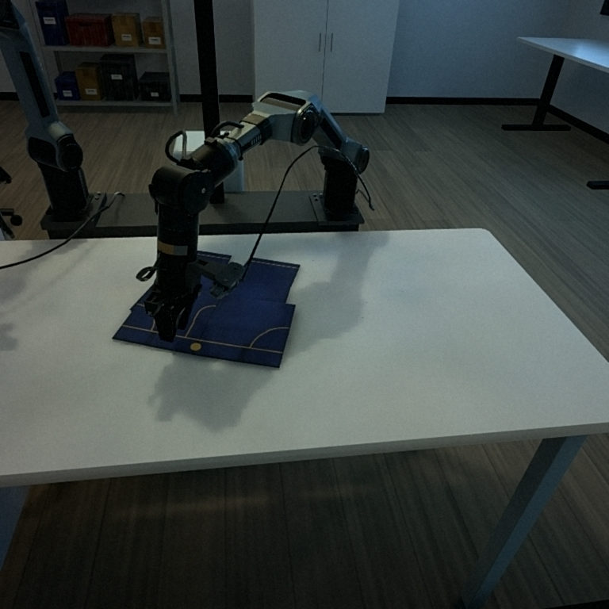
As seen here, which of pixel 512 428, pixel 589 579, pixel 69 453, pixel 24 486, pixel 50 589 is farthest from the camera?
pixel 24 486

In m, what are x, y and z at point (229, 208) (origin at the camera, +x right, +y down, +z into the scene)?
(-0.182, -0.233, 1.174)

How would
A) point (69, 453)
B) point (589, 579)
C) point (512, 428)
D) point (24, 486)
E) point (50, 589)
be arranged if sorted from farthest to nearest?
point (24, 486), point (589, 579), point (50, 589), point (512, 428), point (69, 453)

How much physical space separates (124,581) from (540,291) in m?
1.184

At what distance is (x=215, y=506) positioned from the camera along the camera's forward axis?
1.370m

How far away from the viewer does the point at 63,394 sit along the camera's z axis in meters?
0.699

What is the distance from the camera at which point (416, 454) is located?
1.539 m

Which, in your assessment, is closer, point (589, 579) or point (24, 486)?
point (589, 579)

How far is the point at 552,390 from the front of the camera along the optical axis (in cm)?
74.8

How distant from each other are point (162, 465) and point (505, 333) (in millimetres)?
606

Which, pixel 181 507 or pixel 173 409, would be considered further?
pixel 181 507

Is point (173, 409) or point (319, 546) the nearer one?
point (173, 409)

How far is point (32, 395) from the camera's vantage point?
0.695 metres

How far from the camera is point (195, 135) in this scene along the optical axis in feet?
4.162

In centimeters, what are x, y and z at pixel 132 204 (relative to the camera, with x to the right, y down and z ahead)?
(-41.4, -23.9, 116.4)

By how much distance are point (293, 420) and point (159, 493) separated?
0.904 meters

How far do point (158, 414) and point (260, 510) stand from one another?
81.4 centimetres

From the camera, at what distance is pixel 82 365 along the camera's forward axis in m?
0.747

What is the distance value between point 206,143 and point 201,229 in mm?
443

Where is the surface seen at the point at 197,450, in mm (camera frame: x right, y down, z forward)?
(-139, 191, 632)

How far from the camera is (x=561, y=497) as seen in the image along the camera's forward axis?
4.724 ft

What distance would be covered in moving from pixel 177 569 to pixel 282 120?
1.108 metres

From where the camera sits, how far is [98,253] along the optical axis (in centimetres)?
100.9
